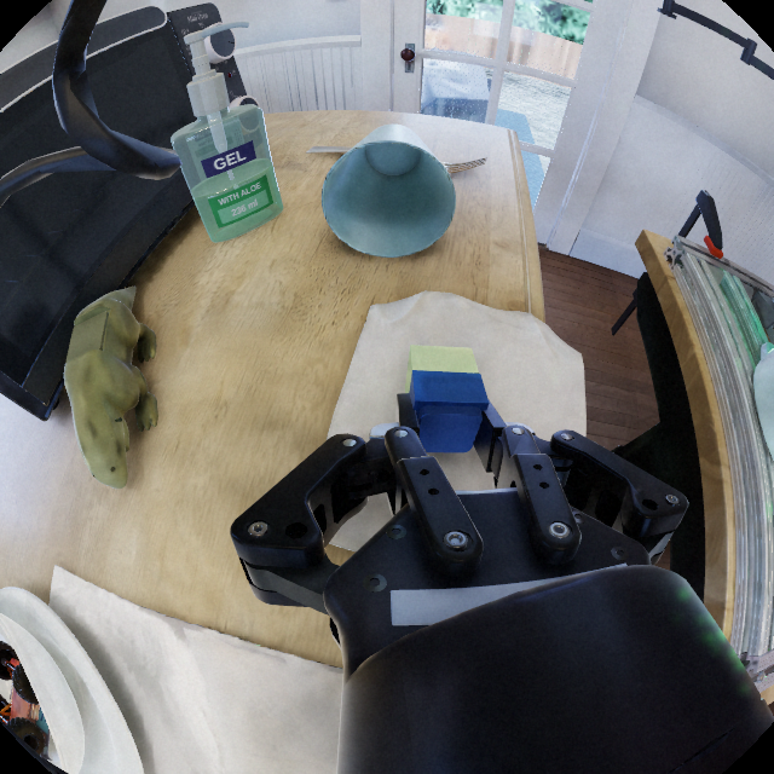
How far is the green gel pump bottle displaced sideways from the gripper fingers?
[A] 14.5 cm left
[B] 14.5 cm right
A
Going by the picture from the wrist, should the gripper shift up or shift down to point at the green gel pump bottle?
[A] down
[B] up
B
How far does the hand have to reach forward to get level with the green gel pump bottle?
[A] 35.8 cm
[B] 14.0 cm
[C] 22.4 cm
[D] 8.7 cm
D
